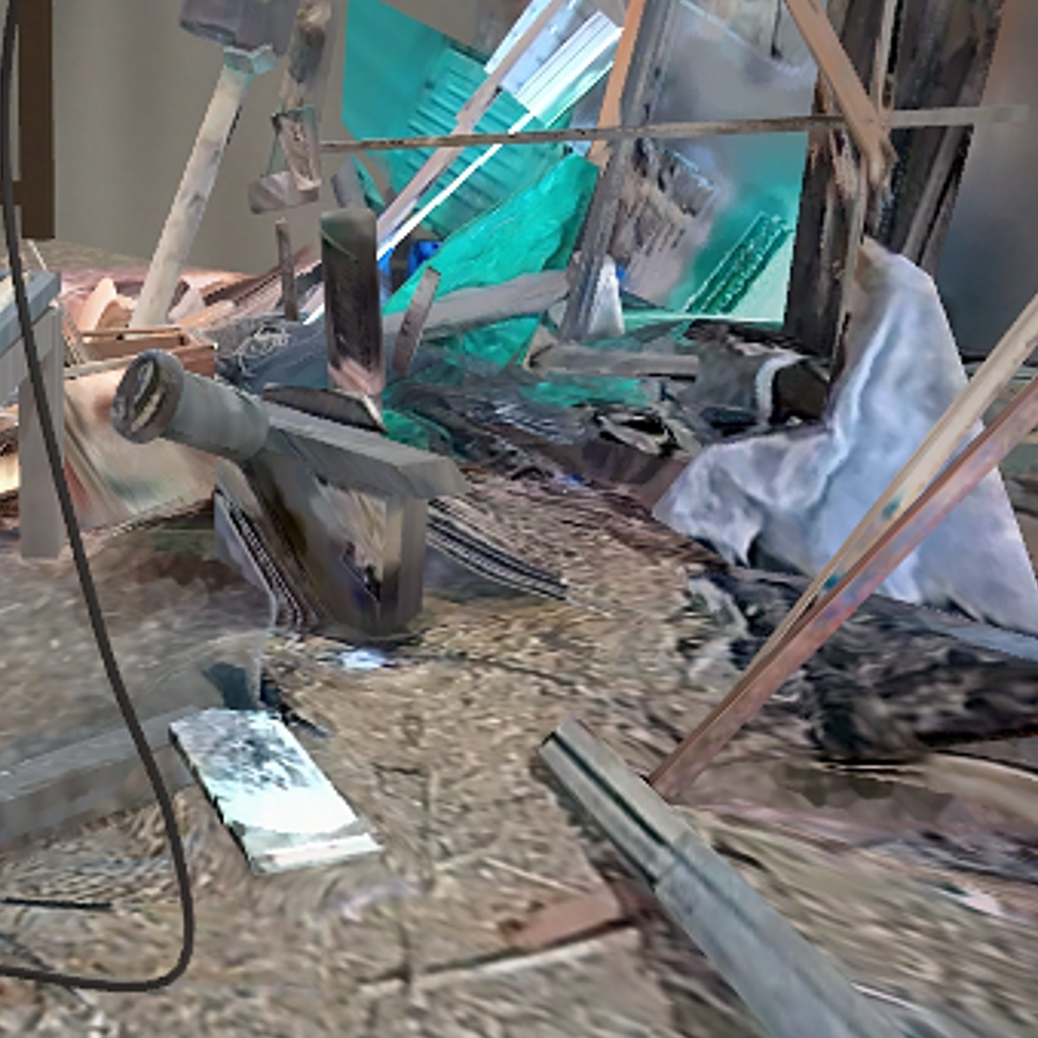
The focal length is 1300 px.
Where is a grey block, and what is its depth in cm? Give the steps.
Position in the image: (93, 785)
Edges: (34, 756), (63, 832)
Size in the image = √((63 − 34)² + (832 − 756)²) = 81 px
True size ≈ 6.2 cm
Depth = focal length × true size / size in the image = 1300 × 6.2 / 81 = 99.5 cm
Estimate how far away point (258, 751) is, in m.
1.041
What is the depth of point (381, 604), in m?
1.259
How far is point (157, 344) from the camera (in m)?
1.668
